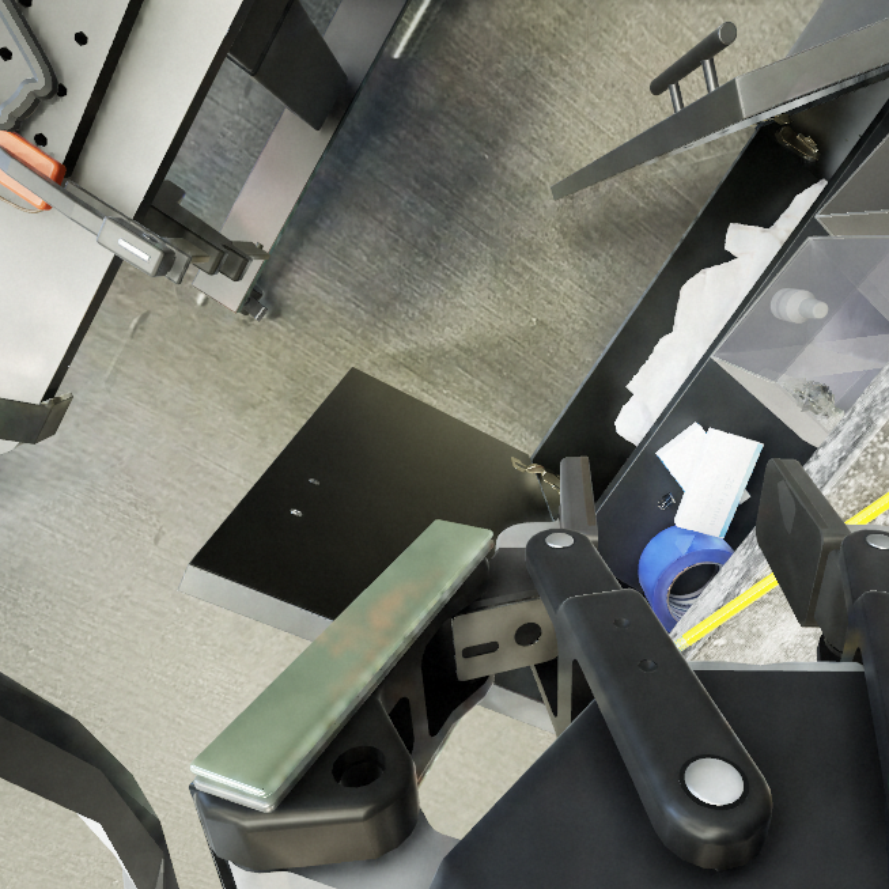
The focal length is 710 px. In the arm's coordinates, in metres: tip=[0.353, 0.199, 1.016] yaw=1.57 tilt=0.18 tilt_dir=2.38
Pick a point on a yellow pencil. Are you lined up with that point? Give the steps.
Yellow pencil: pixel (685, 638)
Going straight down, the gripper lands at: (485, 280)
Offset right in the image ≈ 0.075 m
Offset up in the image ≈ -0.159 m
Image right, in the arm's axes = (cos(yaw), sin(yaw)) = (cos(1.57), sin(1.57)) = (0.001, 1.000)
Image up, in the arm's axes = (-sin(yaw), cos(yaw)) = (-1.000, 0.001)
Move = offset right × image right + offset up × image up = 0.075 × (0.001, 1.000) + (-0.159) × (-1.000, 0.001) = (0.159, 0.075) m
New position = tip + move = (0.353, 0.199) + (0.159, 0.075) = (0.512, 0.274) m
Length of the move = √(0.159² + 0.075²) = 0.176 m
Lined up (within 0.02 m)? 0.176 ≥ 0.02, so no
